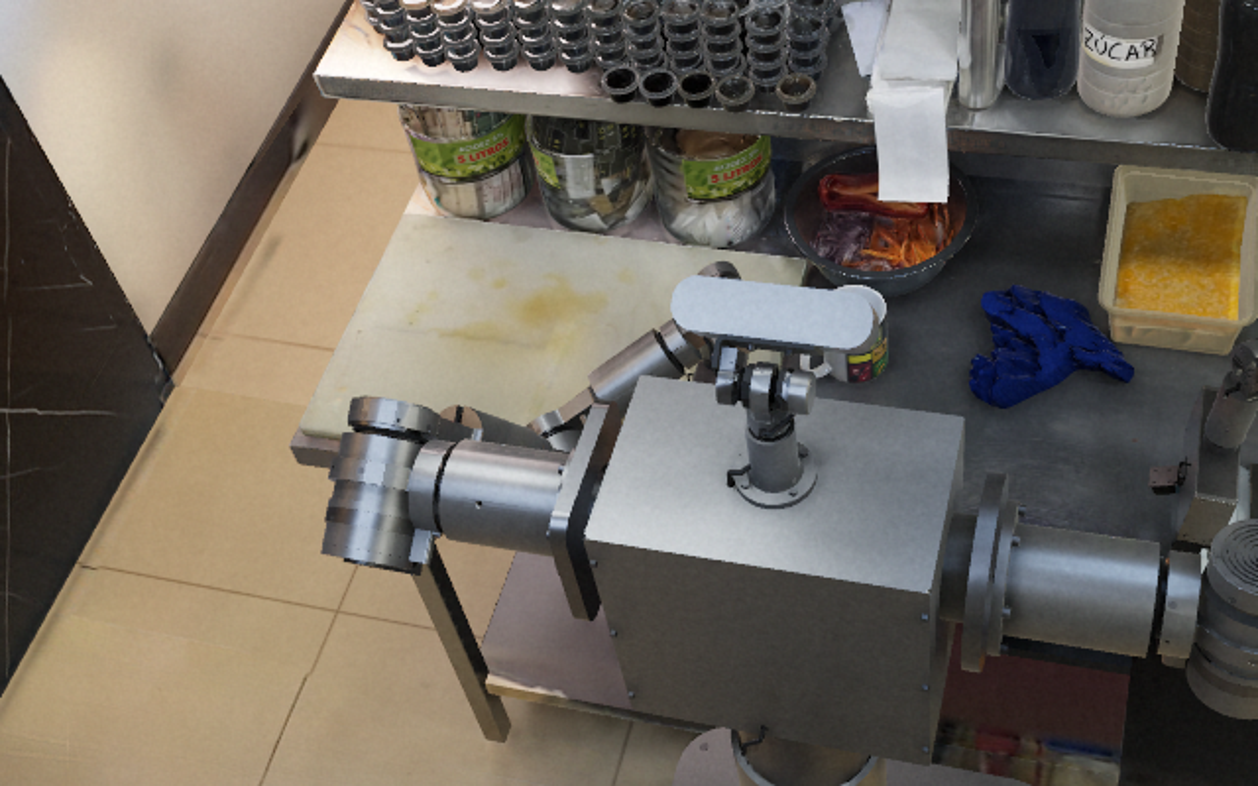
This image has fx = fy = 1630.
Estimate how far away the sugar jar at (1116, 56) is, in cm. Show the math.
Physical size ~ 9.8 cm
Edge pixels: (1081, 54), (1175, 60)
Apparent size = sqrt((1175 - 1081)**2 + (60 - 54)**2) = 94 px
Distance = focal length * physical size / apparent size = 1630 * 9.8 / 94 = 169.9 cm
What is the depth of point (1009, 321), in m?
2.043
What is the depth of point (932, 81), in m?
1.818
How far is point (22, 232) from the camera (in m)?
2.919
